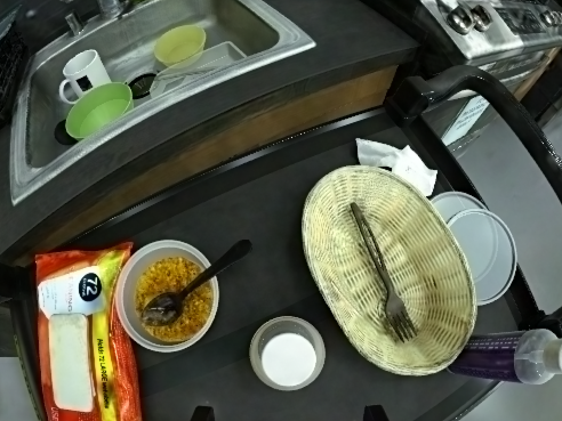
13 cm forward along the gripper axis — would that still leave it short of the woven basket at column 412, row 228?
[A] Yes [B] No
[A] Yes
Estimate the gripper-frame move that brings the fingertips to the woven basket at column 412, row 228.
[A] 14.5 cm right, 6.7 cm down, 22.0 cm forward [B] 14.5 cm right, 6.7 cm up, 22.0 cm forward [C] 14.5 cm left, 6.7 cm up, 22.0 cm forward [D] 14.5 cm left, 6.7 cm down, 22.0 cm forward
[B] 14.5 cm right, 6.7 cm up, 22.0 cm forward
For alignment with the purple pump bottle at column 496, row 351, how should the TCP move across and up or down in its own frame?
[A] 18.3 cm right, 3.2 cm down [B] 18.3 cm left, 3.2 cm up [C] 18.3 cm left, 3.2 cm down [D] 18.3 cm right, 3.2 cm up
[A] 18.3 cm right, 3.2 cm down
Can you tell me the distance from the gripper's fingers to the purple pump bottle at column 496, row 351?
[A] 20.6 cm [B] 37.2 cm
[A] 20.6 cm
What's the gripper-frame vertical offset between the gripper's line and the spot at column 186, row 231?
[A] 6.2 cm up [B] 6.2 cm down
[A] 6.2 cm up
